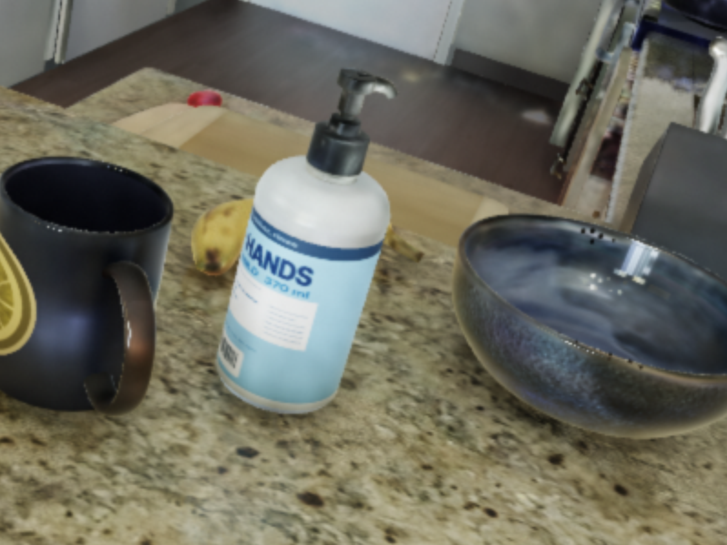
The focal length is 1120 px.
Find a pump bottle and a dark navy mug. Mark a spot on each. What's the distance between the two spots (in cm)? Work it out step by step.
Pump bottle: at (274, 338), depth ≈ 55.4 cm
Dark navy mug: at (102, 265), depth ≈ 50.3 cm
Gap in the image plane ≈ 8.4 cm
Depth gap = 55.4 − 50.3 = 5.1 cm
Distance = √(gap in the image plane² + depth gap²) = √(8.4² + 5.1²) = 9.8 cm
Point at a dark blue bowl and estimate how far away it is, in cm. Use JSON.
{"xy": [516, 298], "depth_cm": 72.3}
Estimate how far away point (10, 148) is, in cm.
79.1
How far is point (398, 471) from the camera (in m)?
0.563
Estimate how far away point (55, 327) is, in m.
0.516
